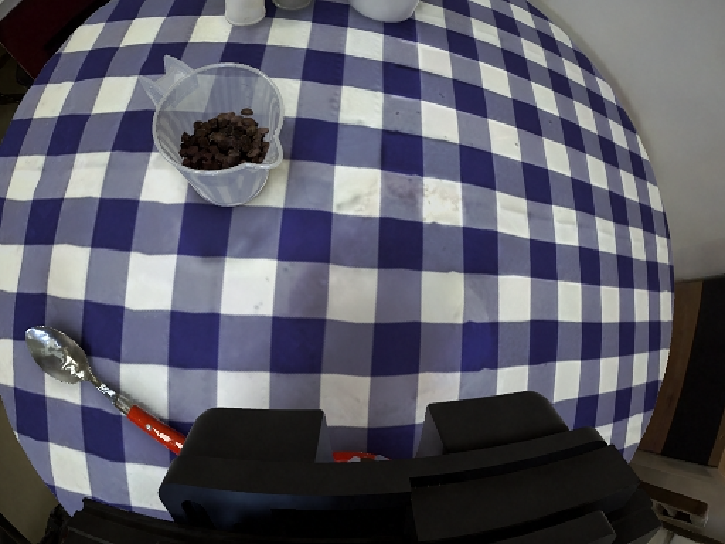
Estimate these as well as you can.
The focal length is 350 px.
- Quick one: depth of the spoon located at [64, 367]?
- 207mm
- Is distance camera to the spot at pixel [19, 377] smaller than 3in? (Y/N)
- N
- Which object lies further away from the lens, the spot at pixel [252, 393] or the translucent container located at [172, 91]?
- the spot at pixel [252, 393]
